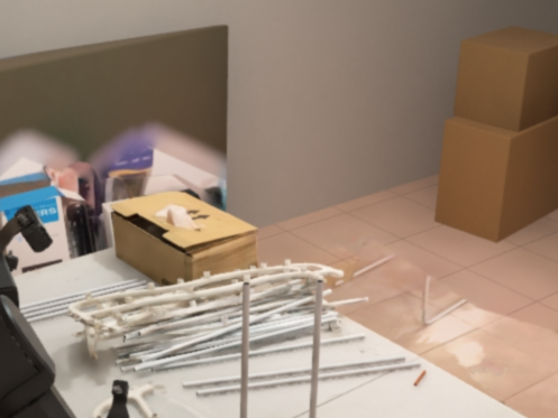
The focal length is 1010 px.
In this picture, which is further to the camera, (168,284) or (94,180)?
(94,180)

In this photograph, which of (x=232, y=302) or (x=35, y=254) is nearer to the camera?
(x=232, y=302)

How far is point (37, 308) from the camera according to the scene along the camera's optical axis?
7.824 ft

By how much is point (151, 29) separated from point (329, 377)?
2130 millimetres

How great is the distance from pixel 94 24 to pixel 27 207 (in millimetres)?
2330

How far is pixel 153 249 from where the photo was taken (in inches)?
98.38

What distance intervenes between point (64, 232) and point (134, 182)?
0.607m

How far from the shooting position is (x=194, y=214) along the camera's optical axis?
258.8 centimetres

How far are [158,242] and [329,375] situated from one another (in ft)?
1.890

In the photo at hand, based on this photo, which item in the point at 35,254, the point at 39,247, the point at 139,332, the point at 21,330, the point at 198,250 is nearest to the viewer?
the point at 21,330

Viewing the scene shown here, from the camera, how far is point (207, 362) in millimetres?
2196

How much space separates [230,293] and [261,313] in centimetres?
9.1

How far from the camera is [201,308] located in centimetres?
228.9

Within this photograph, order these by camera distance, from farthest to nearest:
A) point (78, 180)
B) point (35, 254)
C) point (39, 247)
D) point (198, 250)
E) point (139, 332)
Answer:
point (78, 180) → point (35, 254) → point (198, 250) → point (139, 332) → point (39, 247)

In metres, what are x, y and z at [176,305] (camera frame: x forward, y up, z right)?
(2.282, -0.218, -0.231)

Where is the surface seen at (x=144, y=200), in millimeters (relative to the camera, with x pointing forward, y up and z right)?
(2655, 24, -354)

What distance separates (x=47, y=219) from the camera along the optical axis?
3.313 m

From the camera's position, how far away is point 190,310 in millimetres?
2282

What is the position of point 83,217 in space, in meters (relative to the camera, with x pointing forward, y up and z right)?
(3.527, -0.031, -0.682)

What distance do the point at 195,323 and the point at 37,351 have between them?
0.976 meters

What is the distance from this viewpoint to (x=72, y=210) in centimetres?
350.7

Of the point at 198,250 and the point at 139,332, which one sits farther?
the point at 198,250

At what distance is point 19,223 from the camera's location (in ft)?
4.944
